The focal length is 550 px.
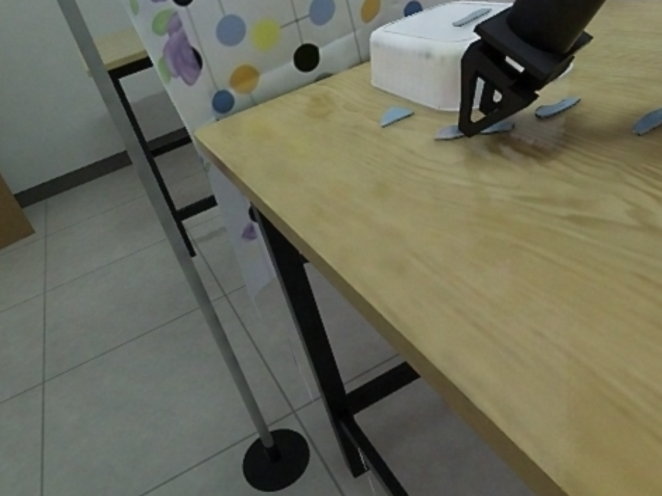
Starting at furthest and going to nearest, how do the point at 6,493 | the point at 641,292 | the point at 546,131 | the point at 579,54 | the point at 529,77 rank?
the point at 6,493
the point at 579,54
the point at 546,131
the point at 529,77
the point at 641,292

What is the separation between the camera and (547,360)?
0.283 meters

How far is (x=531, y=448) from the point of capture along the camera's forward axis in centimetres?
24.4

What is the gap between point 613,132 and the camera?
465 mm

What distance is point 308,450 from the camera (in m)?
1.191

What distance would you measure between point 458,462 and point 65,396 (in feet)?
3.635

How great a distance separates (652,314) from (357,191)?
259mm

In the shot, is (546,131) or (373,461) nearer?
(546,131)

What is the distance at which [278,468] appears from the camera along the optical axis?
3.835 ft

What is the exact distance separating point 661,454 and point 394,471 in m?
0.956

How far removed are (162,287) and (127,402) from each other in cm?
54.3

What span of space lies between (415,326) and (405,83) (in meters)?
0.411

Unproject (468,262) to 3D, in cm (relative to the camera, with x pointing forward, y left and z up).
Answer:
(36.6, -8.9, -0.9)

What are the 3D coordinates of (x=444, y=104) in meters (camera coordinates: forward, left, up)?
(0.596, -0.121, 0.154)

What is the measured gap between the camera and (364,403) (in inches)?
41.78

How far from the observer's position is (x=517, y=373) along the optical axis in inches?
11.04

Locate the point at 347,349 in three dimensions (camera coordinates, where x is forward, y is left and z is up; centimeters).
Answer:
(144.2, -4.1, -26.1)

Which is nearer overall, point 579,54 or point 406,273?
point 406,273

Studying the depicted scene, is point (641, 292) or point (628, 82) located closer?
point (641, 292)

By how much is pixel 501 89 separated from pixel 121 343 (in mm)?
1548

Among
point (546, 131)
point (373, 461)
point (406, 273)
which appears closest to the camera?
point (406, 273)

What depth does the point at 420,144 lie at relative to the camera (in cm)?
54.4

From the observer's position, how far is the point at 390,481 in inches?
34.76
